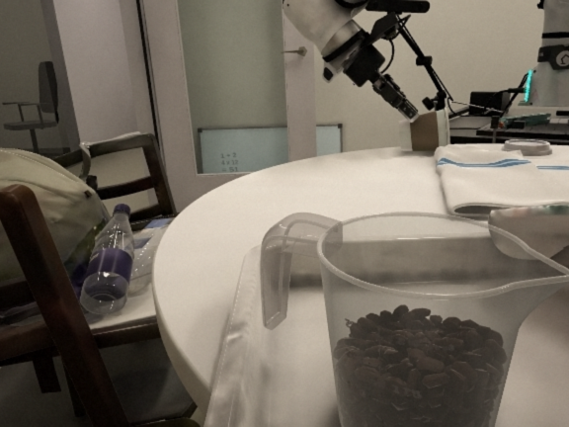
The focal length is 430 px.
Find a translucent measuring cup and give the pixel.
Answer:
(396,353)

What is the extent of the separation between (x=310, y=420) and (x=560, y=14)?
3.696ft

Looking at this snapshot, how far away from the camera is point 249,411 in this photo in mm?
187

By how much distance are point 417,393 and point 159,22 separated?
255.2 centimetres

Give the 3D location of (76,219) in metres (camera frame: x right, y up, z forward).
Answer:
(-0.330, -0.010, 0.699)

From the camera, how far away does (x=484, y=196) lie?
48.6 cm

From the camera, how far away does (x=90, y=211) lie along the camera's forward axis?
29.17 inches

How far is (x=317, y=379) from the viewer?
224 mm

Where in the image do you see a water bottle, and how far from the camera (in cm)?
(102, 275), 63.3 cm

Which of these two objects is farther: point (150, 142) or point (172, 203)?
point (172, 203)

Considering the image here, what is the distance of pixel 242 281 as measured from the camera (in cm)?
26.8

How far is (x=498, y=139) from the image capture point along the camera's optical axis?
3.213ft

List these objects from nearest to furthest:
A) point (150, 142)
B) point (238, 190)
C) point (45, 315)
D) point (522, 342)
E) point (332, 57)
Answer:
point (522, 342) → point (45, 315) → point (238, 190) → point (332, 57) → point (150, 142)

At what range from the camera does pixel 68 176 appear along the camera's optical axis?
79.0 centimetres

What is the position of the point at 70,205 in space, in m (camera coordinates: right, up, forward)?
(-0.339, 0.013, 0.699)

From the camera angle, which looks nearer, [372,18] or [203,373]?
[203,373]

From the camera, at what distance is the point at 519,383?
0.695 feet

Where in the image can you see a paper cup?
(434, 133)

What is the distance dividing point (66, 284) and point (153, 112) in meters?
2.132

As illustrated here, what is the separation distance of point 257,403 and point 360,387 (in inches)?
2.47
